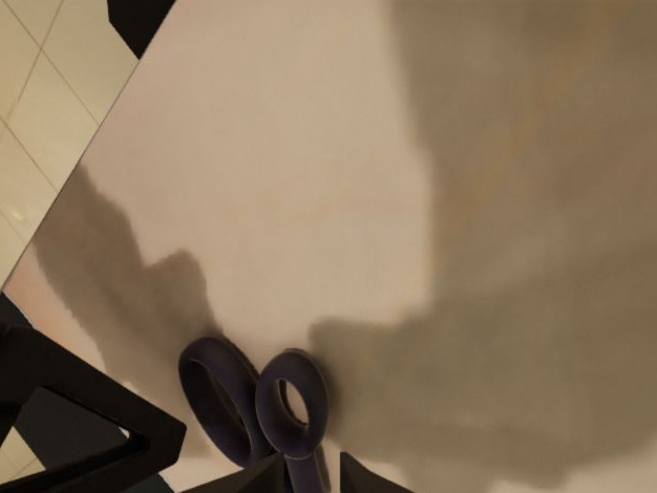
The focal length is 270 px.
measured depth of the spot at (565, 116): 8.6 centimetres
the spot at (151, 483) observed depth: 20.1 centimetres
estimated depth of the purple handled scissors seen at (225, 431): 14.7 centimetres
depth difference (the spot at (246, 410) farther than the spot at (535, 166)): 4.2 centimetres
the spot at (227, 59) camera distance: 11.5 centimetres
